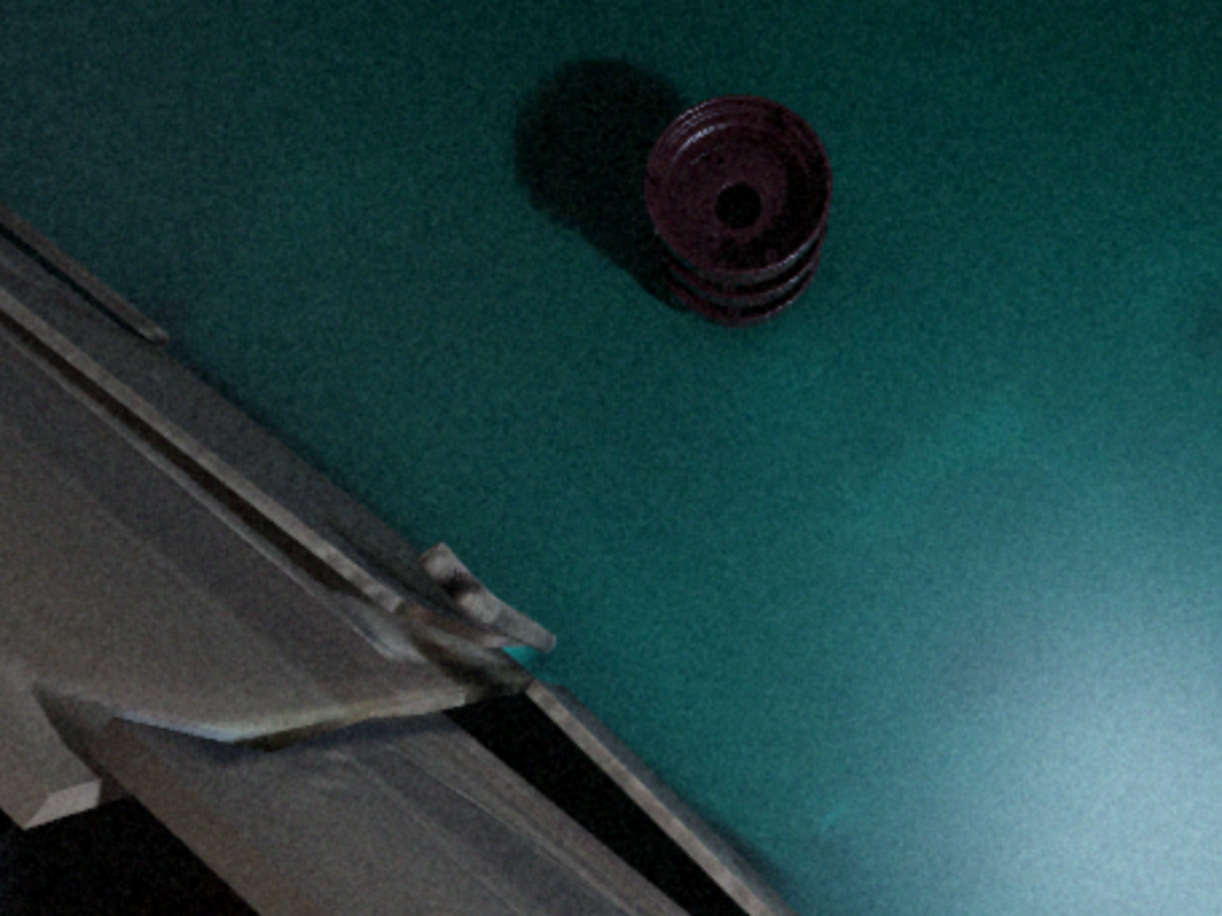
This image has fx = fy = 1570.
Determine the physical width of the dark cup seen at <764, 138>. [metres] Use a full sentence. The width across the dark cup seen at <764, 138> works out to 0.061 m.
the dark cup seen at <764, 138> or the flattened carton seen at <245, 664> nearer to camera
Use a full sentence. Measured from the camera, the closer of the dark cup seen at <764, 138> and the flattened carton seen at <245, 664> is the flattened carton.
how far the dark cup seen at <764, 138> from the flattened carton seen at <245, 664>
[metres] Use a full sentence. As the crow flies, the dark cup seen at <764, 138> to the flattened carton seen at <245, 664> is 0.284 m.
